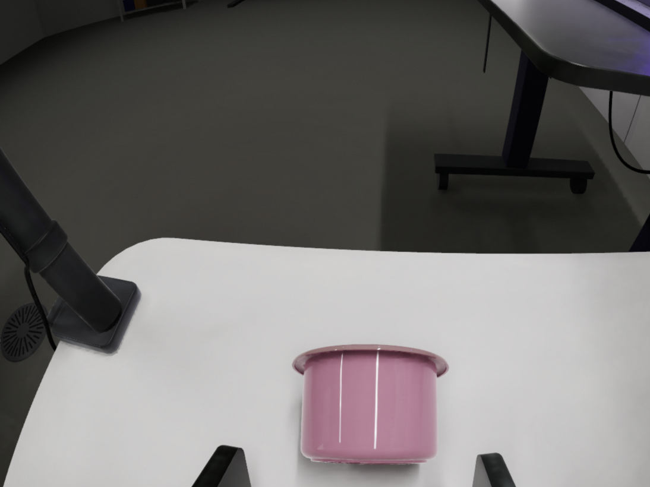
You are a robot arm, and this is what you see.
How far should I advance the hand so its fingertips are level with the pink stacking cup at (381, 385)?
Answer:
The pink stacking cup at (381, 385) is 1.3 centimeters ahead.
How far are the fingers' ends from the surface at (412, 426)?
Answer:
2.1 centimeters, roughly.
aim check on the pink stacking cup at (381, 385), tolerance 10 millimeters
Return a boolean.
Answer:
False
